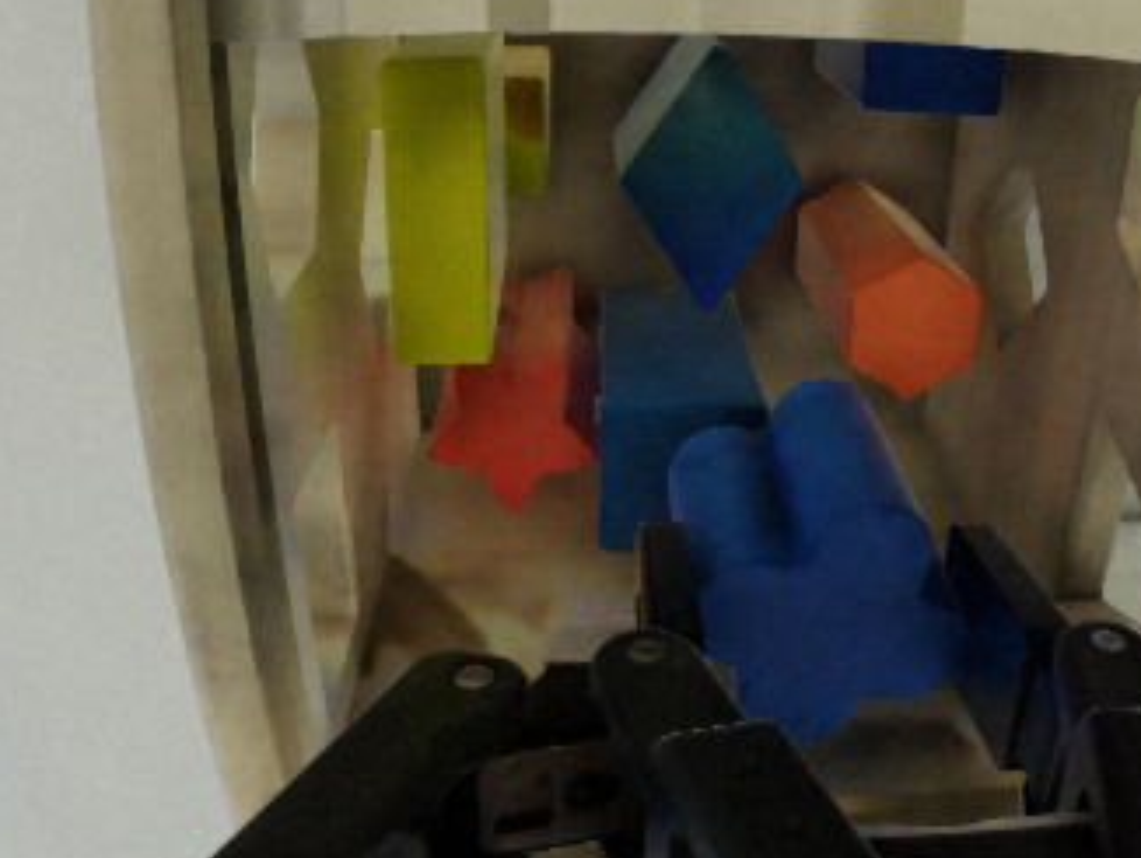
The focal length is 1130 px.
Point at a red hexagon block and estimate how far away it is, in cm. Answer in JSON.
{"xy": [918, 344], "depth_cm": 19.5}
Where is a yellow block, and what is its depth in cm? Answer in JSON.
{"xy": [449, 131], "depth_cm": 14.6}
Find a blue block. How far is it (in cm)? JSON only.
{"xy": [799, 541], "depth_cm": 15.1}
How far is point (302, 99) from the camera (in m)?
0.155
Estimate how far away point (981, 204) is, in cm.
22.0
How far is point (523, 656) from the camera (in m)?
0.189
